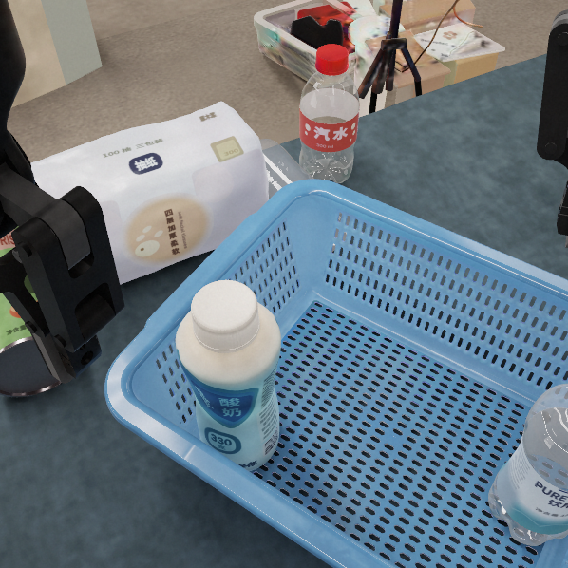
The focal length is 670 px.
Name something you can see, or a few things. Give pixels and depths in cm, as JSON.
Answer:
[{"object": "clear soda bottle", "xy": [324, 140], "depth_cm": 65.2}, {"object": "blue basket", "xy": [311, 249], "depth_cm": 58.5}, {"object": "clear water bottle", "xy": [536, 497], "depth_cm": 41.3}, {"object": "yogurt bottle", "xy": [245, 426], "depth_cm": 44.3}]

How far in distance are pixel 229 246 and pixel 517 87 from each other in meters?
0.497

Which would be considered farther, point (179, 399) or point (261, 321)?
point (179, 399)

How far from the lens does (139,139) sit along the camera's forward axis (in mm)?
585

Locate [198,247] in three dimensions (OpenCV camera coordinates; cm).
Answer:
(-8.2, -3.5, 63.3)

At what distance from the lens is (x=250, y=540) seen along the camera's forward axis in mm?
470

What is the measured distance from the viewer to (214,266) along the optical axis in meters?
0.501

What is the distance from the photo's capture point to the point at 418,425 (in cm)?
52.7

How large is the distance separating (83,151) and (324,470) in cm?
33.3

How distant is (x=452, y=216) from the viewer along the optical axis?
0.677m

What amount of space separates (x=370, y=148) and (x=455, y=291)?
0.888 ft

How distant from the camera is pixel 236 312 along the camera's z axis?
379 millimetres

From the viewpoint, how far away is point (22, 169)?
0.673 ft

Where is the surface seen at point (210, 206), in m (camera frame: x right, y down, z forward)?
(-0.066, -0.070, 0.601)

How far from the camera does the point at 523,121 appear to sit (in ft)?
2.548

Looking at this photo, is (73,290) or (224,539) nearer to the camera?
(73,290)

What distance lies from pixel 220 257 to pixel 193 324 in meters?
0.126

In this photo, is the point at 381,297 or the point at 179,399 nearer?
the point at 179,399
